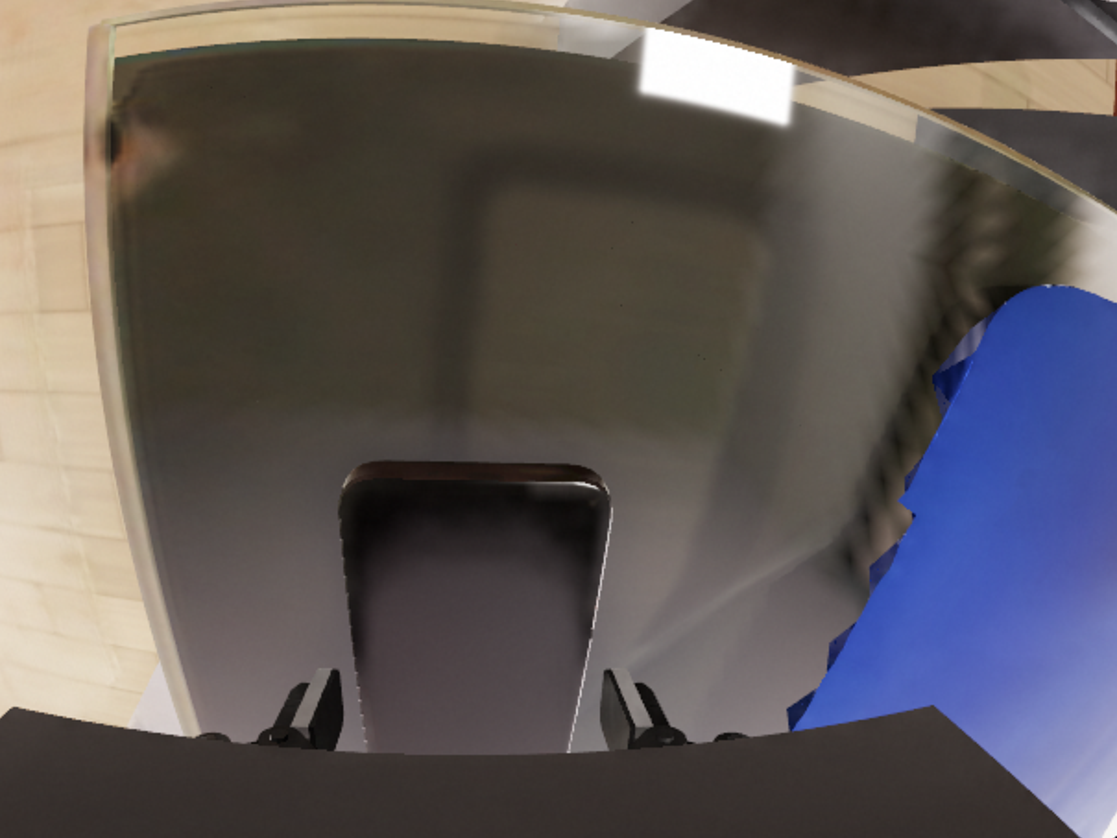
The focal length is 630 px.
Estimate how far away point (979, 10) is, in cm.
14.5
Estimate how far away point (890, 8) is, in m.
0.182
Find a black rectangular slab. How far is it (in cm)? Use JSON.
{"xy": [456, 652], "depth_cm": 20.0}
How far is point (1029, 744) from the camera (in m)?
0.261
